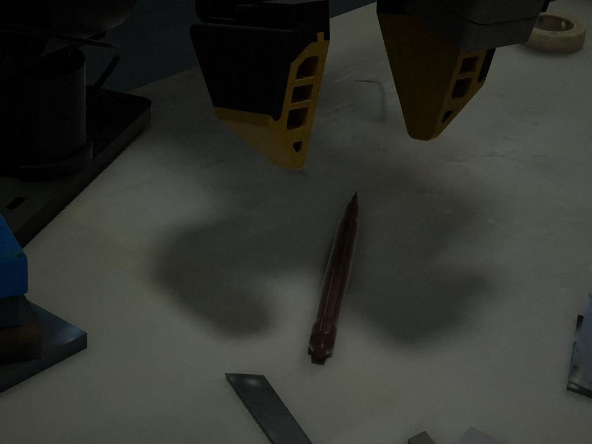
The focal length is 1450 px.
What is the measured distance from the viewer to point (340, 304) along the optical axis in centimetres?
70.6

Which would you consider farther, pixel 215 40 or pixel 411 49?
pixel 411 49

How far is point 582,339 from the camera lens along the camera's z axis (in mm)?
694

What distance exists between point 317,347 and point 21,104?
218 millimetres

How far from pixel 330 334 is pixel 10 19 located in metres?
0.225

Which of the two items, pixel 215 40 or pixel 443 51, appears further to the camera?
pixel 443 51

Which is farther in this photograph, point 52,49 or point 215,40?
point 52,49

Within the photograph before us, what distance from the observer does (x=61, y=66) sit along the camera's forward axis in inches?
30.55

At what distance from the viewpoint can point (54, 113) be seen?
0.773 meters

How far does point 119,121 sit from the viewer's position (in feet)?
2.817

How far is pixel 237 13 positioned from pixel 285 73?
0.119 ft

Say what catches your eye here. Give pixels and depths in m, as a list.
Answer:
- brown pen [333, 291]: 0.710 m
- grey metal strip [251, 394]: 0.647 m

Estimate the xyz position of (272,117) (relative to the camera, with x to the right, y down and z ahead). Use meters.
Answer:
(-0.009, -0.042, 0.582)

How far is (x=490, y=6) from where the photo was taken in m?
0.540

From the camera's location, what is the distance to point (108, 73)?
2.796 ft

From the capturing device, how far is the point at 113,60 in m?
0.840

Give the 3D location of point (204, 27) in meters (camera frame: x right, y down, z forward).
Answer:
(-0.038, -0.081, 0.601)

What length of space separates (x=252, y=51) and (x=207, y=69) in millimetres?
31
